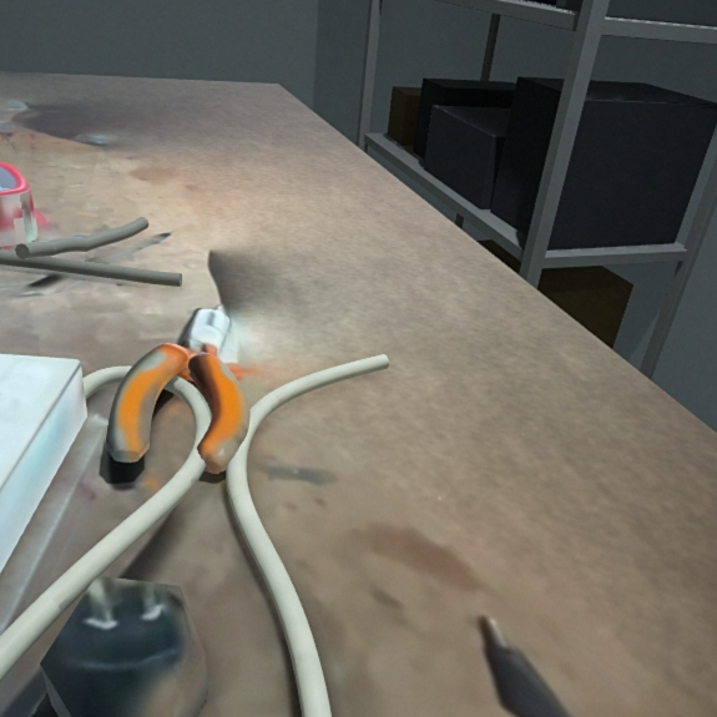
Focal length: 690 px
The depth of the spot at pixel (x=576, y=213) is 135.3 cm.
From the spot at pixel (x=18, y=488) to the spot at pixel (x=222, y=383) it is 10.7 cm.
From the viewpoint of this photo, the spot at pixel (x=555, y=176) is 124.1 cm away.
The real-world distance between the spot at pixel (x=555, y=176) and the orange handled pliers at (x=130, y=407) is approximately 110.0 cm.
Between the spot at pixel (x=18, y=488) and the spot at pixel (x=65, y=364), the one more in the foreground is the spot at pixel (x=18, y=488).
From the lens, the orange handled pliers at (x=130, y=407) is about 30.5 cm away.
